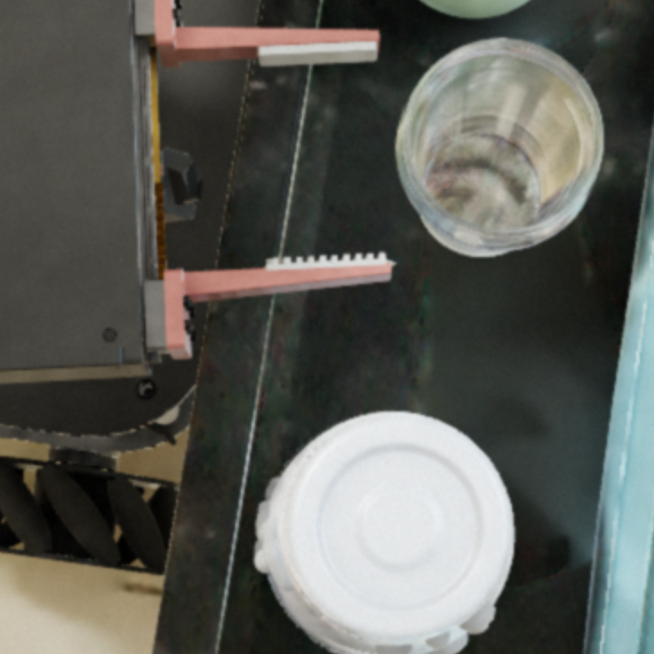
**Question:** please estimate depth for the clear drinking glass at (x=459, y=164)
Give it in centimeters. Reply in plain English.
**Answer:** It's 93cm away.

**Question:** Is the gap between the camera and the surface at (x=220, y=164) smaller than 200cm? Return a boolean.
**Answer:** True

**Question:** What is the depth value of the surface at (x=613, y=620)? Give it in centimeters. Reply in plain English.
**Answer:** 86cm, roughly.

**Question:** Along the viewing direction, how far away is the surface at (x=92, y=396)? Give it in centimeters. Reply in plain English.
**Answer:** The camera is 151cm from the surface at (x=92, y=396).

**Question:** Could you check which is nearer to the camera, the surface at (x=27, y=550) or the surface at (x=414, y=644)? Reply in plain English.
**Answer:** The surface at (x=414, y=644) is nearer.

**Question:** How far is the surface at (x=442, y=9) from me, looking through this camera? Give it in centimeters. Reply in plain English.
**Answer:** Roughly 93cm from the viewpoint.

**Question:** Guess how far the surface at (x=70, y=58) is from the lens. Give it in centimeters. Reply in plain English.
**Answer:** Somewhere near 82cm.

